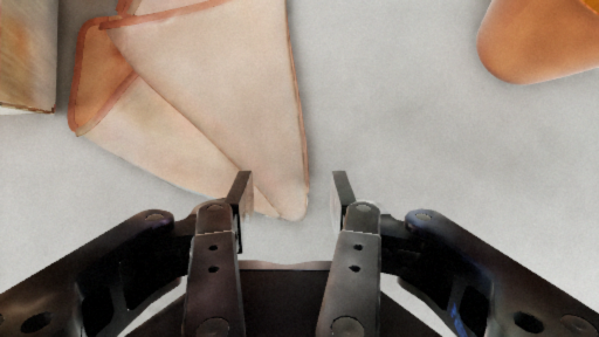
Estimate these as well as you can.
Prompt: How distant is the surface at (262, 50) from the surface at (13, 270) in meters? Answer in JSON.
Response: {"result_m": 0.196}

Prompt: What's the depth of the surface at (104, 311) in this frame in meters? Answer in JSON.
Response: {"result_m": 0.095}

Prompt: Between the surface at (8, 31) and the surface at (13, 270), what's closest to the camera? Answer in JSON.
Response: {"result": "surface at (8, 31)"}

